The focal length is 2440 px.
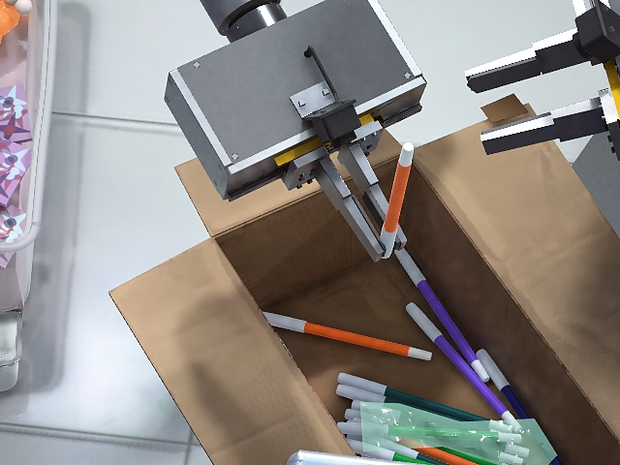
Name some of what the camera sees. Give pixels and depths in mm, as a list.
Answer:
- navy marker (506, 387): 1952 mm
- translucent green wrapper (386, 422): 1907 mm
- orange marker (397, 190): 1514 mm
- purple marker (468, 371): 1962 mm

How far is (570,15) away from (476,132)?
90.9cm

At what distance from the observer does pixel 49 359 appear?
256.4 cm

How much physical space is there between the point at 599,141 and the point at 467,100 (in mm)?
173

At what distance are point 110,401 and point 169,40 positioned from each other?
48.9 cm

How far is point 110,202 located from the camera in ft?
8.79

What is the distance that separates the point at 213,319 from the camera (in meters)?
1.86

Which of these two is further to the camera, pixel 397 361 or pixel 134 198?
pixel 134 198

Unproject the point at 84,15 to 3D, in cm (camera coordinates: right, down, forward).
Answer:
(-26.2, -25.3, 283.8)

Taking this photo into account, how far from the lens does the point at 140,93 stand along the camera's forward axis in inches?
109.02

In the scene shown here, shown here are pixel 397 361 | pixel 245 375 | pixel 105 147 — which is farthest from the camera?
pixel 105 147

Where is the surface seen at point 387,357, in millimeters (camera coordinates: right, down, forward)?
(63, 102, 1981)

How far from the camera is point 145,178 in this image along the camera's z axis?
269.9cm

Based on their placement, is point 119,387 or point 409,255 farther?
point 119,387

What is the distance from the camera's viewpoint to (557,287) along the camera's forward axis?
186.7 centimetres

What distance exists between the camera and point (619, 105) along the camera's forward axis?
1393mm

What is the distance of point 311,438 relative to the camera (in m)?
1.80

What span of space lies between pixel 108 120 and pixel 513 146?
4.490 ft
